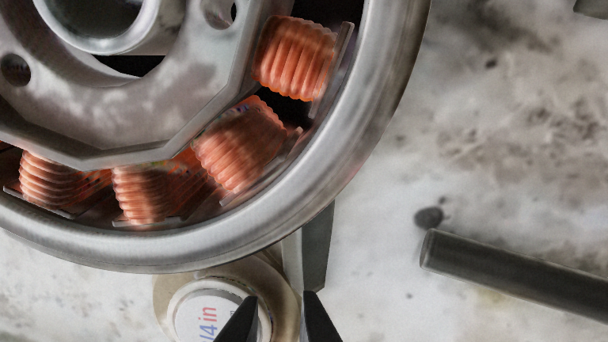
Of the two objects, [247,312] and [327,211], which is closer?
[247,312]

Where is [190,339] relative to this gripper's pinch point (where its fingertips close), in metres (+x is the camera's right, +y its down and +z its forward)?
(-0.030, 0.016, 0.020)

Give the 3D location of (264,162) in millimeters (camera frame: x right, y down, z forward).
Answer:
(-7, -1, 73)

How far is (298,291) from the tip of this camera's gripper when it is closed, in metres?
0.017

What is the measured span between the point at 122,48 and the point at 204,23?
0.064ft

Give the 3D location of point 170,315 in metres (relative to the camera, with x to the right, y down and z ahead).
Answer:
(-0.042, 0.046, 0.131)

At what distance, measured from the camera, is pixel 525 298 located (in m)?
0.106

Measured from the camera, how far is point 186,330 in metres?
0.129

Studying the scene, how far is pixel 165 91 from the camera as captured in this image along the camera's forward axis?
74mm

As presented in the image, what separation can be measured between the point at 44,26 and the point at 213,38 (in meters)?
0.040

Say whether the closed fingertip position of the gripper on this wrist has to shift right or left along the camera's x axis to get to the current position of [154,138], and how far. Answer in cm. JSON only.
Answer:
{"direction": "left", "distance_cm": 2.2}

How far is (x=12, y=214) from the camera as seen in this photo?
0.084 meters

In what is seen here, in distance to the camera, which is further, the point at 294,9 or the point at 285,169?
the point at 294,9

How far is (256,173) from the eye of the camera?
7.3 centimetres

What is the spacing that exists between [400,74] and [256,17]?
2.4 cm

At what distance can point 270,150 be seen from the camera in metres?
0.075

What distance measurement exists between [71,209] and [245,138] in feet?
0.136

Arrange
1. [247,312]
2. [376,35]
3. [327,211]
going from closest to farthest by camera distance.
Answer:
[376,35] → [247,312] → [327,211]

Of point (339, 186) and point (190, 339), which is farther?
point (190, 339)

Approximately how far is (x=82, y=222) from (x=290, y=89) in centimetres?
5.3

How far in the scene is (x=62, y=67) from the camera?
0.261 feet

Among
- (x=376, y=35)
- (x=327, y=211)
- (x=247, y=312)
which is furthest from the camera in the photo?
(x=327, y=211)

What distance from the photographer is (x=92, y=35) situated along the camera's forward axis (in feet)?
0.259

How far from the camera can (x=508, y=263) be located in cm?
10.5

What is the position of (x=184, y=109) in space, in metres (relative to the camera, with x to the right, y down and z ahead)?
(-0.022, -0.011, 0.075)

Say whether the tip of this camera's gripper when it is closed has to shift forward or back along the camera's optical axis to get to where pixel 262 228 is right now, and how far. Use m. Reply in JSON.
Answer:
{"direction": "back", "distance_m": 0.035}
